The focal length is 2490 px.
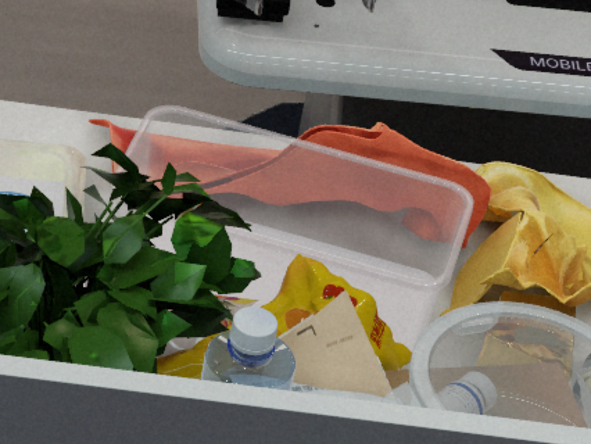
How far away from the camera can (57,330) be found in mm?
1644

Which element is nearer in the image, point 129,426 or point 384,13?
point 129,426

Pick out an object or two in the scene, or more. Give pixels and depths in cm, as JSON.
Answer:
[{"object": "yellow cloth", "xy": [579, 233], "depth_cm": 212.0}]

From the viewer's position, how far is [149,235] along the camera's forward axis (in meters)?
1.733

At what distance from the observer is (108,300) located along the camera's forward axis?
1.665 metres

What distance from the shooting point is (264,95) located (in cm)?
349.0

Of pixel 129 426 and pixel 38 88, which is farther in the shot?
pixel 38 88

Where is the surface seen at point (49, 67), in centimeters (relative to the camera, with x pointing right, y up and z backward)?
(-34.3, 21.5, -346.4)

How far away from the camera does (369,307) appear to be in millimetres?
1866

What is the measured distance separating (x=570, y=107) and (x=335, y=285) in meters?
0.552

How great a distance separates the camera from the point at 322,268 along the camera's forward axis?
1874 millimetres

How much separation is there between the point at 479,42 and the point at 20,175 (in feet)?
1.737

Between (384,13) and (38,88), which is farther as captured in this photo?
(38,88)

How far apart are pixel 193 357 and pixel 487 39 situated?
0.657 meters

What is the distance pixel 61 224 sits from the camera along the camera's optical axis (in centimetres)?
168.7

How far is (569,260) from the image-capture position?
1989 millimetres

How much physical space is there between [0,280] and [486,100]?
78.6cm

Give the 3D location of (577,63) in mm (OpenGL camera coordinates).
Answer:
(266, 150, -2350)
